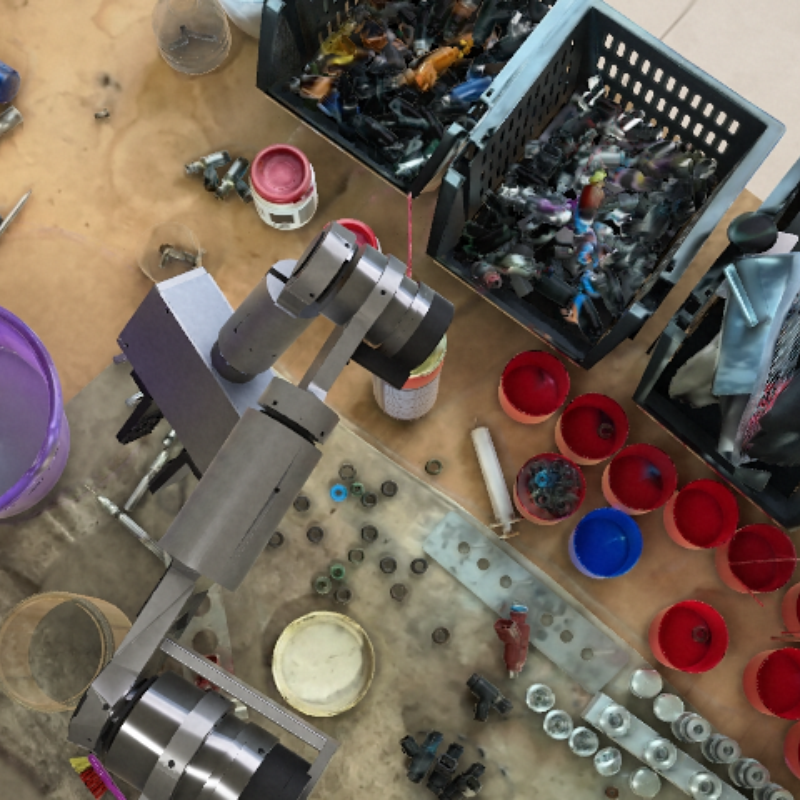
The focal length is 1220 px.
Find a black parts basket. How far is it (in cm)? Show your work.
Position in the image: (740, 154)
Endpoints: (501, 309), (683, 56)
Apparent size = sqrt((683 - 501)^2 + (309 - 56)^2) = 312 px
Actual size: about 24.6 cm
Depth = focal length * actual size / apparent size = 1220 * 24.6 / 312 = 96.2 cm
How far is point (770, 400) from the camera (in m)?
0.971
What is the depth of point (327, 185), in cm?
106.8
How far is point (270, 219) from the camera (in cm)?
103.5
